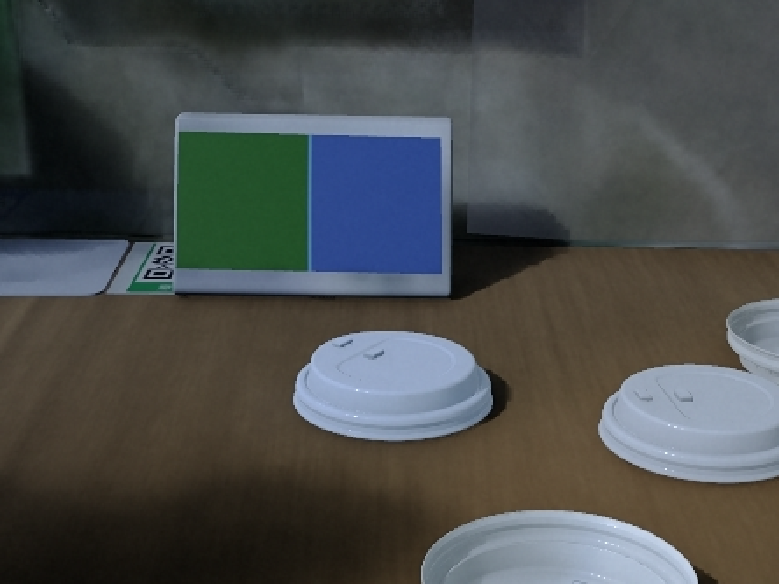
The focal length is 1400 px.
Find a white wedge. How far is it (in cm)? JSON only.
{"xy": [267, 221], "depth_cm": 68.6}
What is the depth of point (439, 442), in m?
0.541
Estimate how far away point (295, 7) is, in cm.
72.6
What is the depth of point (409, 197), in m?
0.689
